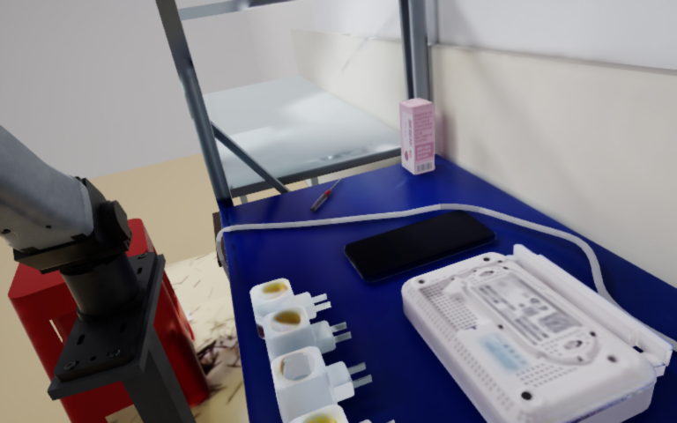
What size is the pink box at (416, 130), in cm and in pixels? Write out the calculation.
True span ≈ 12.8 cm
Opposite edges: (416, 98), (418, 174)
Apparent span = √((418 - 416)² + (174 - 98)²) = 76 px
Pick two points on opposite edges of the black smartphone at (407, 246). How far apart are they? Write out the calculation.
True span ≈ 17.1 cm
Opposite edges: (353, 265), (481, 222)
Apparent span = √((481 - 353)² + (265 - 222)²) = 135 px
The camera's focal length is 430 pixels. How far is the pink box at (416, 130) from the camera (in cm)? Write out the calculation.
Depth = focal length · true span / apparent span = 430 · 12.8 / 76 = 72.4 cm
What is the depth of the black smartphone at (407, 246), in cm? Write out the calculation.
Depth = focal length · true span / apparent span = 430 · 17.1 / 135 = 54.5 cm
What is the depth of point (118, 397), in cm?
113.0
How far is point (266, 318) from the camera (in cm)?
37.8
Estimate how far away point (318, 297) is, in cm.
44.1
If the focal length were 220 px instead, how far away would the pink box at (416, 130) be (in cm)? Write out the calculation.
Depth = focal length · true span / apparent span = 220 · 12.8 / 76 = 37.1 cm
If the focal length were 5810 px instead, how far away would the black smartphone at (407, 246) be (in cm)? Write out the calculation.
Depth = focal length · true span / apparent span = 5810 · 17.1 / 135 = 735.9 cm
